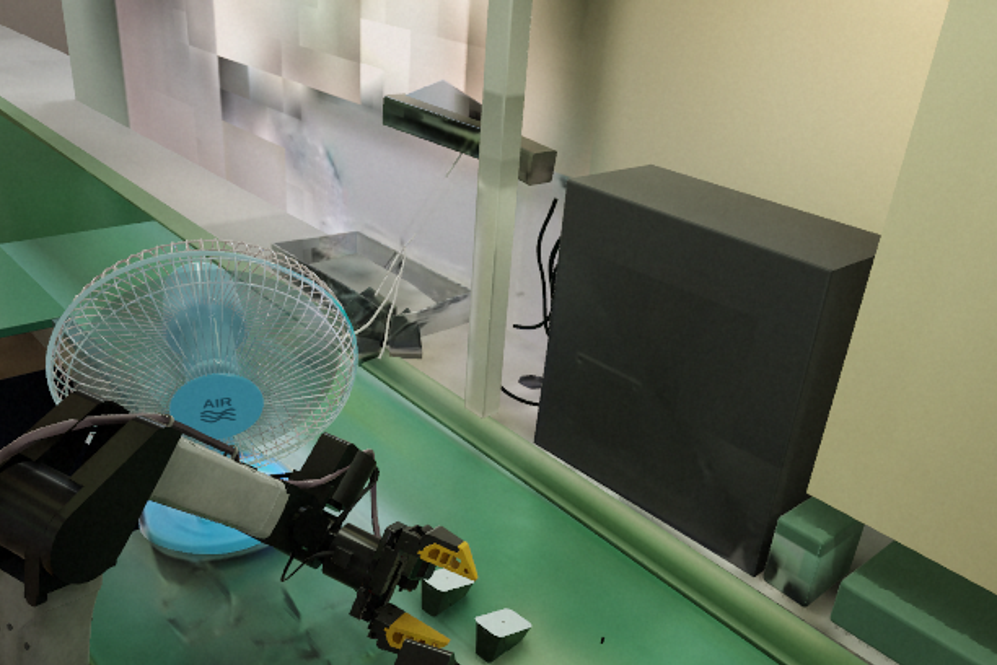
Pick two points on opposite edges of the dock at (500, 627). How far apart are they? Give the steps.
Physical span ≈ 6.6 cm
Opposite edges: (475, 646), (518, 614)
Apparent span = √((518 - 475)² + (646 - 614)²) = 54 px
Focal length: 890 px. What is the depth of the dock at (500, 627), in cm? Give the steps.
Distance = focal length × physical span / apparent span = 890 × 6.6 / 54 = 108.8 cm
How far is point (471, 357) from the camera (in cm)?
150.0
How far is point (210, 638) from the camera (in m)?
1.039
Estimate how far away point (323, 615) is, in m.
1.081
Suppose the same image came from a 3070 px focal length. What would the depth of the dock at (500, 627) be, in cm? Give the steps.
Distance = focal length × physical span / apparent span = 3070 × 6.6 / 54 = 375.2 cm
